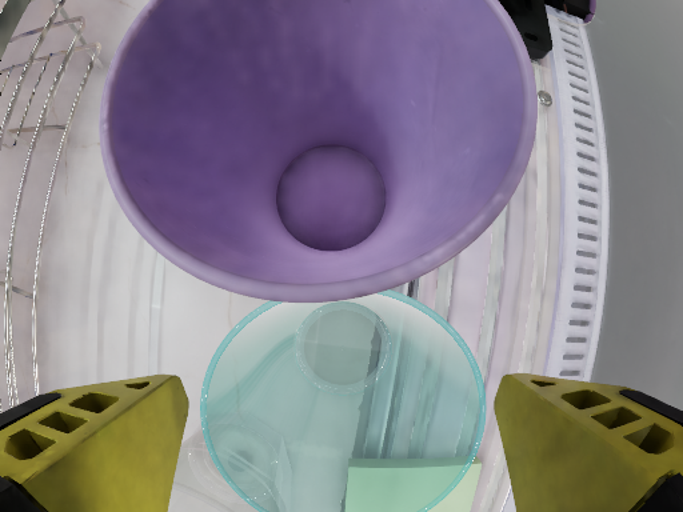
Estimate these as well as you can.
Depth aside, aligning with the metal wire dish rack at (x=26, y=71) needs a move of 0.158m left and 0.118m up.
The three-part move needed to put the fingertips on the surface at (x=214, y=52) is 0.037m left, 0.094m up and 0.027m forward.
Getting the TCP in line with the surface at (x=406, y=118) takes 0.024m right and 0.074m up.
Seen from the wrist camera, the surface at (x=31, y=78) is offset from the fingertips by 0.281m left.
The metal wire dish rack lies at roughly 0.101m from the camera.
